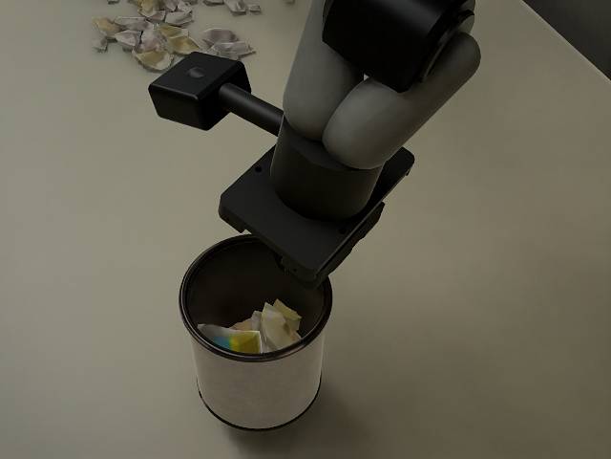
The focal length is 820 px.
extra depth of point (x=237, y=43) over point (x=193, y=97) (m) = 0.392
depth at the pale pinkish-grey fragment at pixel (x=153, y=37) (m) = 0.833
distance between point (x=193, y=97) and the pale pinkish-grey fragment at pixel (x=153, y=37) (m) = 0.424
point (x=589, y=0) z-depth (m) = 0.846
